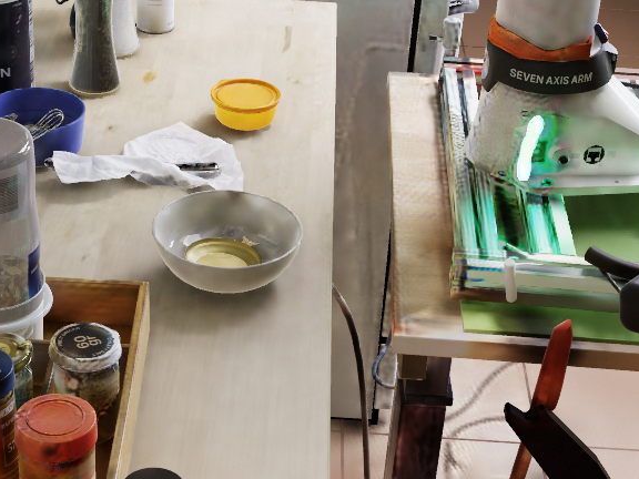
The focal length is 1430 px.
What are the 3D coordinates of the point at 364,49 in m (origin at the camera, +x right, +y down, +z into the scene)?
(0.070, -0.297, 2.239)

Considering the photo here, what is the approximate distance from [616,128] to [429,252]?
244mm

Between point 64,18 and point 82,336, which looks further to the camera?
point 64,18

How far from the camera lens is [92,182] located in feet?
4.952

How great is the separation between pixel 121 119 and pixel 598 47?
0.538 m

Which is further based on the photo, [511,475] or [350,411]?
[350,411]

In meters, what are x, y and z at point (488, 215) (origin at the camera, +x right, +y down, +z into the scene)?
(0.178, -0.025, 1.511)

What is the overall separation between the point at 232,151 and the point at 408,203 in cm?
20.7

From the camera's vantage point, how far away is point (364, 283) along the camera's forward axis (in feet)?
8.090

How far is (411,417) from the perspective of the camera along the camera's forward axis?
179.0 centimetres

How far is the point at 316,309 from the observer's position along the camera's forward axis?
1333 mm

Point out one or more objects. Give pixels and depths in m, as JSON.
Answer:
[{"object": "bowl", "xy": [259, 225], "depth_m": 1.404}, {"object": "white cloth", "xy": [178, 145], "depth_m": 1.589}]

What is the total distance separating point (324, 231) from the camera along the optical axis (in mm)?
1456

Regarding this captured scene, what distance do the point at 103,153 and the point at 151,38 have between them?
0.319m

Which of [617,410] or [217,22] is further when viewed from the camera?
[617,410]

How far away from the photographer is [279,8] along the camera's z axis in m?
1.951

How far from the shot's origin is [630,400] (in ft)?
9.011

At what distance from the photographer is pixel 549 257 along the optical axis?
144.4 centimetres
